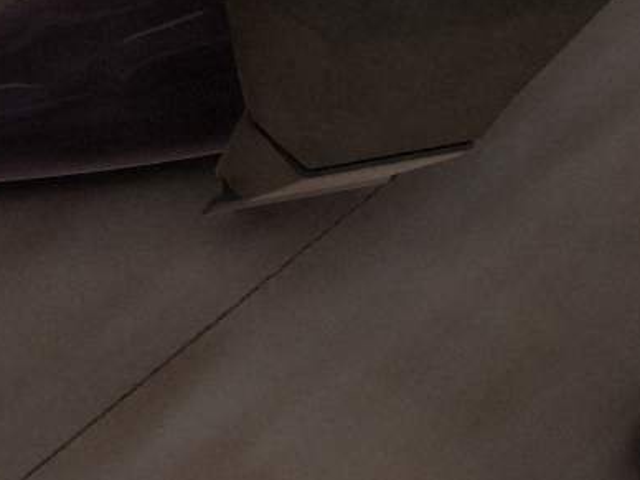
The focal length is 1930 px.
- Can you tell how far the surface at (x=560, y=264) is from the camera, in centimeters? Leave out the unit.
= 37.1
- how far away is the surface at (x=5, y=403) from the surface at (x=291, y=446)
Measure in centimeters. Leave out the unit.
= 5.0
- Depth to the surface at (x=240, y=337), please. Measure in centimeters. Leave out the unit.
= 34.6
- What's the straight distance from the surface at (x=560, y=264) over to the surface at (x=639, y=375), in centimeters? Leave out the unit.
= 2.6
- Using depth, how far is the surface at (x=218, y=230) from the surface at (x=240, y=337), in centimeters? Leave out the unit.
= 2.1
